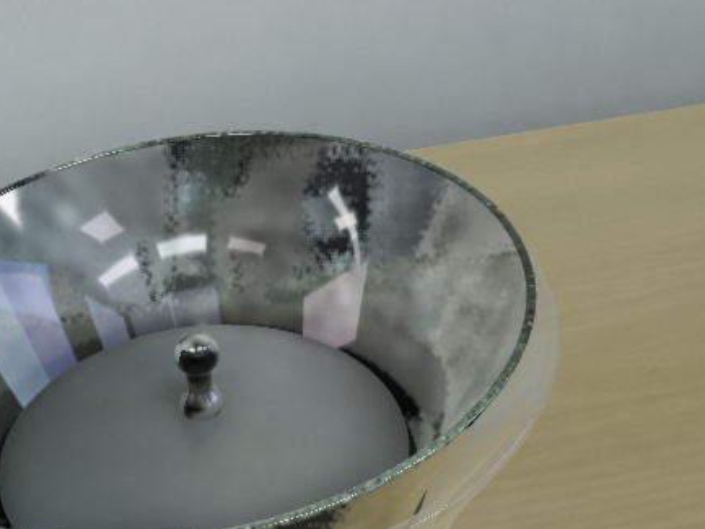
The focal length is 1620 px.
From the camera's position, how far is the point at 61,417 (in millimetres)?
204

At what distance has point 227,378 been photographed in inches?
8.11

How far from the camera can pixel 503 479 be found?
1.742 ft

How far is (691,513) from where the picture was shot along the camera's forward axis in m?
0.513

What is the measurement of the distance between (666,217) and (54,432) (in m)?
0.477

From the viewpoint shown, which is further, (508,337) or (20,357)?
(20,357)

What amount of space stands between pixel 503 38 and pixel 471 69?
22 mm

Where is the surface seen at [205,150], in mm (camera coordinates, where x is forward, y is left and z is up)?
(225, 20, 16)

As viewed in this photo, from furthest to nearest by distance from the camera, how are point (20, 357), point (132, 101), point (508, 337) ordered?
1. point (132, 101)
2. point (20, 357)
3. point (508, 337)

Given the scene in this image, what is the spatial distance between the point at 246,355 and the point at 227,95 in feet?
1.925

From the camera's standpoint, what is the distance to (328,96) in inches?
31.53

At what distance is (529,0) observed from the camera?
2.608ft

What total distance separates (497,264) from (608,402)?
0.371 m

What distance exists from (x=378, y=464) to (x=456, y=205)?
0.035 metres

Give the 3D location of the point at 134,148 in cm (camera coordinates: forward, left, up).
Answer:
(22.4, 3.0, 1.6)

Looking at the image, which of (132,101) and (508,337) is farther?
(132,101)

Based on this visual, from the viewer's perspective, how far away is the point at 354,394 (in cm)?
20.8

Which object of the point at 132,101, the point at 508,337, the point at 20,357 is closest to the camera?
the point at 508,337

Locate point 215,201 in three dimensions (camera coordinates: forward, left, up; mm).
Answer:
(224, 19, 9)

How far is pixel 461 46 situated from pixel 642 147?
0.461ft

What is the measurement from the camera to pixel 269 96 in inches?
31.26

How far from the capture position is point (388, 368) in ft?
0.708

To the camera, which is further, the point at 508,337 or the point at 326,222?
the point at 326,222
